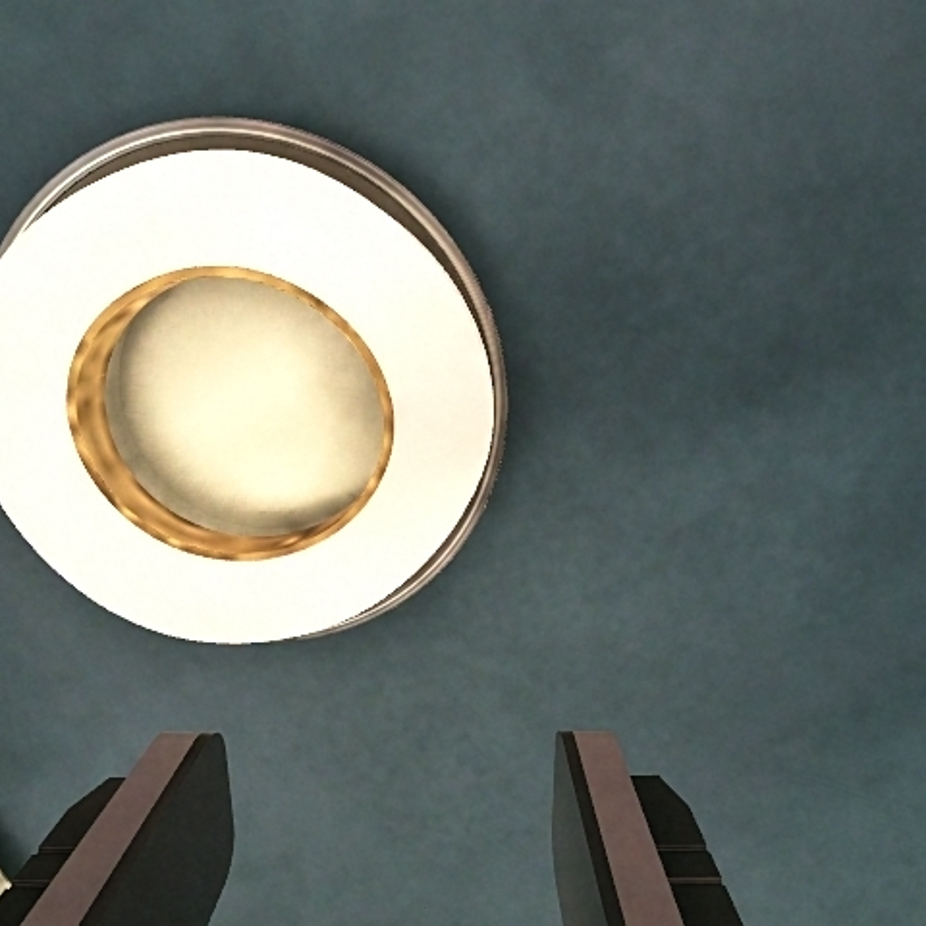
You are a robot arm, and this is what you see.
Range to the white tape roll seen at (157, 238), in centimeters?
15.1 cm

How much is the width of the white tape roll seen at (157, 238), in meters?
0.120 m

